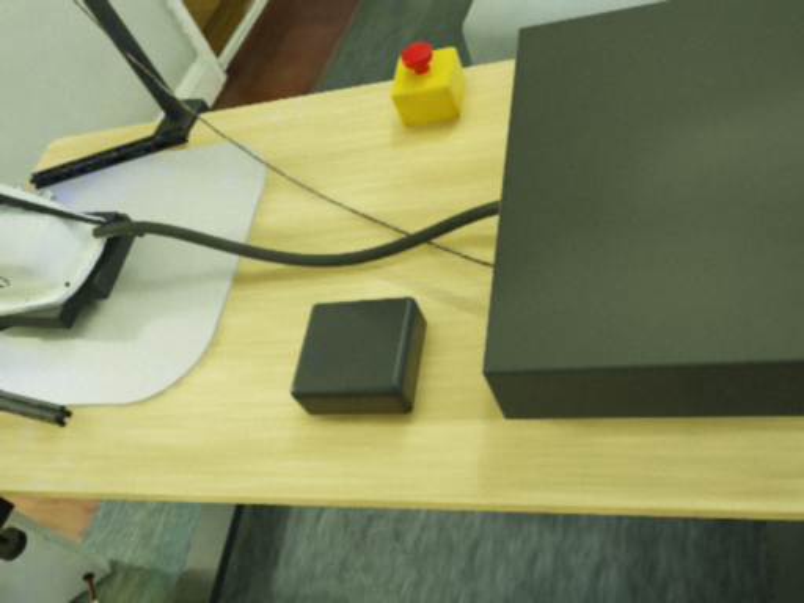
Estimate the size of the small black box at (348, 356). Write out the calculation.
Real size ≈ 12.5 cm
Edges: (300, 356), (422, 356)
Apparent size = 422 − 300 = 122 px
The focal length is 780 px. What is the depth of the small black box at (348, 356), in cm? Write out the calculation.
Distance = focal length × real size / apparent size = 780 × 12.5 / 122 = 79.9 cm
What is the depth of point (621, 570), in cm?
134.3
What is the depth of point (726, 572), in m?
1.288
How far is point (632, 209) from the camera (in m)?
0.725
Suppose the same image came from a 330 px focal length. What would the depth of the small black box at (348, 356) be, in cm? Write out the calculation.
Distance = focal length × real size / apparent size = 330 × 12.5 / 122 = 33.8 cm
